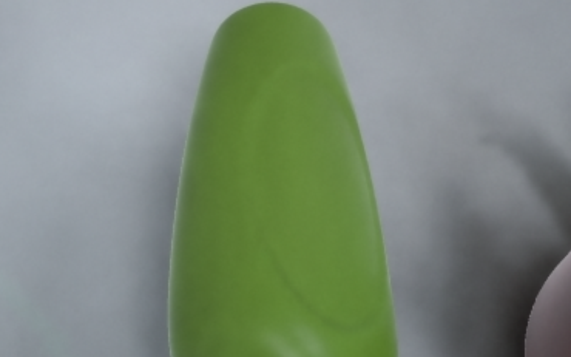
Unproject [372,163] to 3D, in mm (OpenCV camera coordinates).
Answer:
(24, -4, 237)

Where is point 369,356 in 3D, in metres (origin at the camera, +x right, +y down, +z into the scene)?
(0.014, 0.029, 0.138)

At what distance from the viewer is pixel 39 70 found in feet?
0.814

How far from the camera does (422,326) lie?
218 millimetres

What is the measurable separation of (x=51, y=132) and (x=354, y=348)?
0.135 metres

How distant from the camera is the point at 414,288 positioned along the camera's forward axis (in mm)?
222

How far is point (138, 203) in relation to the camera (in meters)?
0.231

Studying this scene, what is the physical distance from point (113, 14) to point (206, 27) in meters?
0.028

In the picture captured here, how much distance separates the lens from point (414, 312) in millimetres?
219

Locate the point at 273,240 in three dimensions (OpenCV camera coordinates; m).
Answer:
(-0.002, 0.010, 0.143)

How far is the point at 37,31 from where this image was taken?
0.254 meters

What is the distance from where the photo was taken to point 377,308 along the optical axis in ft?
0.482

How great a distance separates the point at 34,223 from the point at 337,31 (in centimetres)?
10.4

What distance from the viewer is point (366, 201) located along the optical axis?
0.539 feet

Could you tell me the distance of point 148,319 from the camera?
217mm
